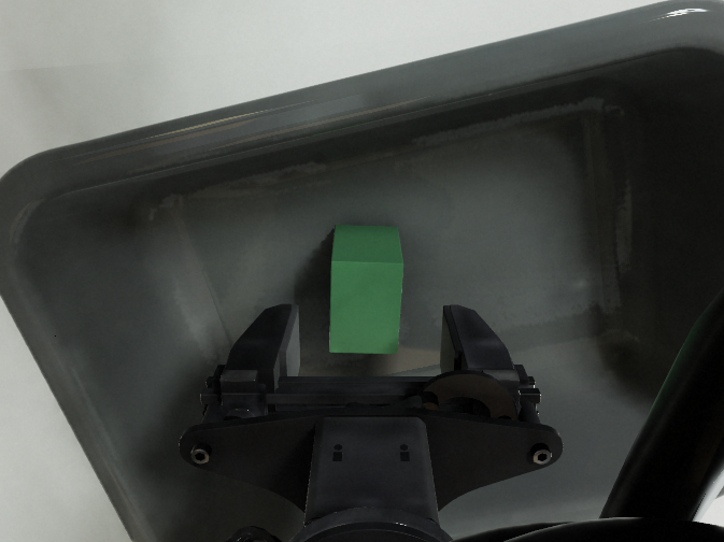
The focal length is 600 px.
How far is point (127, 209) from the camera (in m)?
0.23
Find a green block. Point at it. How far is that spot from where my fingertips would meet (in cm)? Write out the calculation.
Where the fingertips would meet: pixel (370, 329), depth ≈ 21.9 cm
Green block: pixel (356, 289), depth ≈ 21.8 cm
Forward = object depth - fingertip depth = 21.8 - 21.9 = -0.1 cm
Right of the fingertips ≈ -0.5 cm
Down from the fingertips ≈ -1.5 cm
Straight-line distance = sqrt(forward^2 + right^2 + down^2) = sqrt((-0.1)^2 + (-0.5)^2 + (-1.5)^2) = 1.6 cm
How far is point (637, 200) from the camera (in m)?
0.24
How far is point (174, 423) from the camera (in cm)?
24.6
